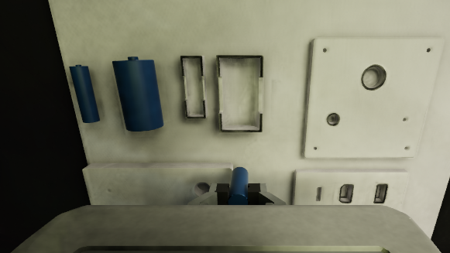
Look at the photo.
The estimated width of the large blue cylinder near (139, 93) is 3 cm.
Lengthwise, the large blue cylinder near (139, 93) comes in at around 6 cm.
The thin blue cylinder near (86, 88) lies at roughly 23 cm from the camera.
